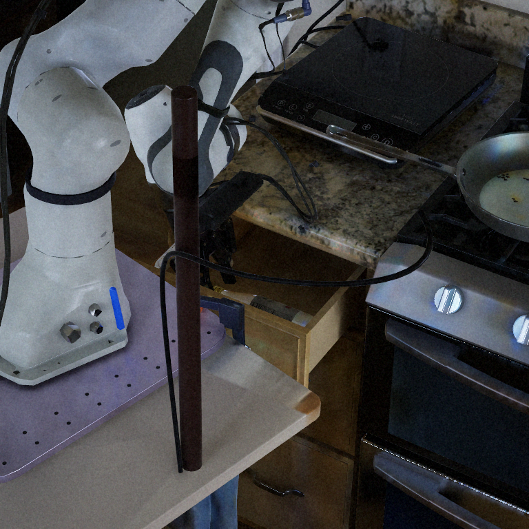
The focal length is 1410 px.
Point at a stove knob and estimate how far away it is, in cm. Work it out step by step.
Pixel: (451, 297)
Edges: (433, 299), (464, 299)
Apparent size = 464 − 433 = 31 px
Real size ≈ 4.5 cm
Depth = focal length × real size / apparent size = 1410 × 4.5 / 31 = 204.7 cm
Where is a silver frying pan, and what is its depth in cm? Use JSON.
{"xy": [494, 195], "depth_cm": 221.8}
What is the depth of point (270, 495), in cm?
265.4
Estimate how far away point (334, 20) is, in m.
2.73
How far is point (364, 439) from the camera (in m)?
2.32
